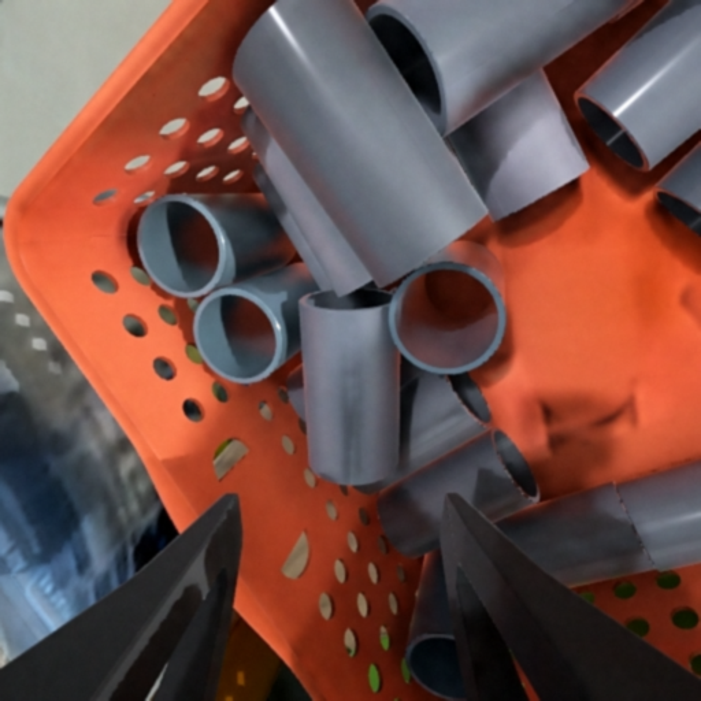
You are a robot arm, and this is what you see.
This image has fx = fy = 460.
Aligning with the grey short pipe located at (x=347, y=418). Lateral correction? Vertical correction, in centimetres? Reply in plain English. 0.1 cm to the right and 0.2 cm up should do it.
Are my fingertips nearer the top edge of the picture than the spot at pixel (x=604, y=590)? Yep.
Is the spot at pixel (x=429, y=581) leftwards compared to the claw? nope
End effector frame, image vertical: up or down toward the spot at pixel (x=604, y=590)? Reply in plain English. Move the hand down.
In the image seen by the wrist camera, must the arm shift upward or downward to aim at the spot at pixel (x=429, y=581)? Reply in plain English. Down, toward the spot at pixel (x=429, y=581).
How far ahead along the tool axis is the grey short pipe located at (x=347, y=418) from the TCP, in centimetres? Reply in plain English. Approx. 3.6 cm.
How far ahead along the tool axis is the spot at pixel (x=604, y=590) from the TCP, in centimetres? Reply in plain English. Still 3.7 cm.
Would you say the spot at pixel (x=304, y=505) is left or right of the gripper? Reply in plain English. The spot at pixel (x=304, y=505)? left.
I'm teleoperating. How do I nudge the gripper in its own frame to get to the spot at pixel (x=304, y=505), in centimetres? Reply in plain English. In the end effector's own frame, reaching the spot at pixel (x=304, y=505) takes a move of 1.4 cm to the left, 4.1 cm down and 4.6 cm forward.
